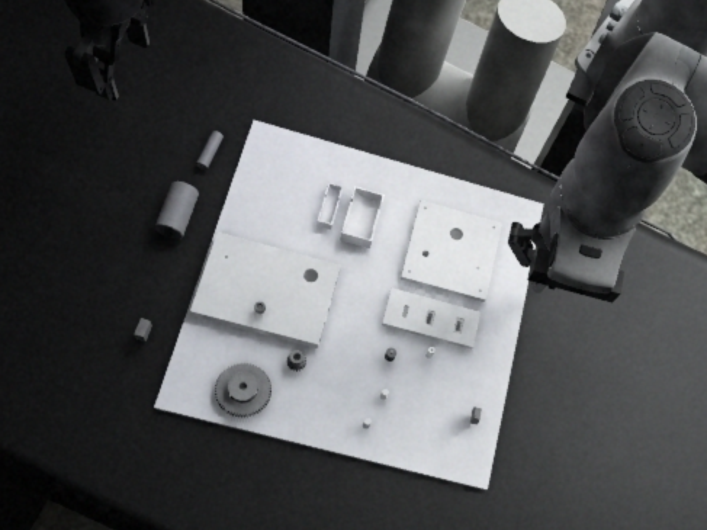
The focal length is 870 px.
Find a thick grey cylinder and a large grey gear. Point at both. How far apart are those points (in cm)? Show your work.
Thick grey cylinder: at (174, 214), depth: about 100.6 cm
Large grey gear: at (248, 375), depth: about 97.0 cm
Difference in the image plane: about 20.8 cm
Depth difference = 100.6 - 97.0 = 3.6 cm
Total distance = sqrt(difference in the image plane^2 + depth difference^2) = sqrt(20.8^2 + 3.6^2) = 21.1 cm
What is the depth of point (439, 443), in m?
1.010
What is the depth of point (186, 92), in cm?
109.3
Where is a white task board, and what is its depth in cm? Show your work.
Location: (428, 240)
Edge pixels: (203, 264), (516, 342)
Apparent span = sqrt((516 - 203)^2 + (342 - 264)^2) = 323 px
Real span: about 38.2 cm
Distance = focal length * real span / apparent span = 870 * 38.2 / 323 = 102.9 cm
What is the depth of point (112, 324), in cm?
98.4
